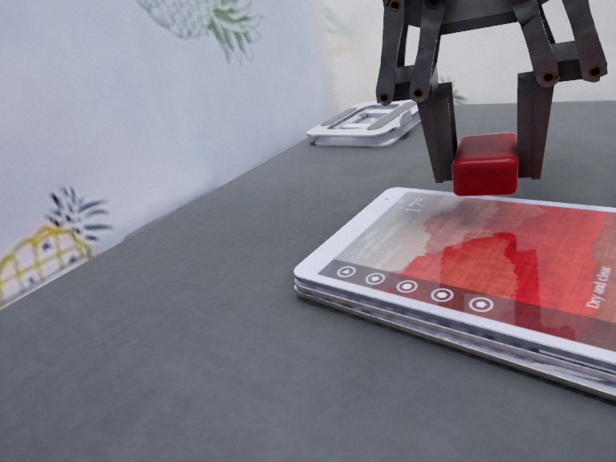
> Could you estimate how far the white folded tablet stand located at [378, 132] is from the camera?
The camera is separated from the white folded tablet stand located at [378, 132] by 512 mm.
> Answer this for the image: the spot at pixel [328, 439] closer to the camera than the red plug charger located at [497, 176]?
yes
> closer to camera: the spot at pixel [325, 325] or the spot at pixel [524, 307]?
Measured from the camera, the closer of the spot at pixel [325, 325] and the spot at pixel [524, 307] is the spot at pixel [524, 307].
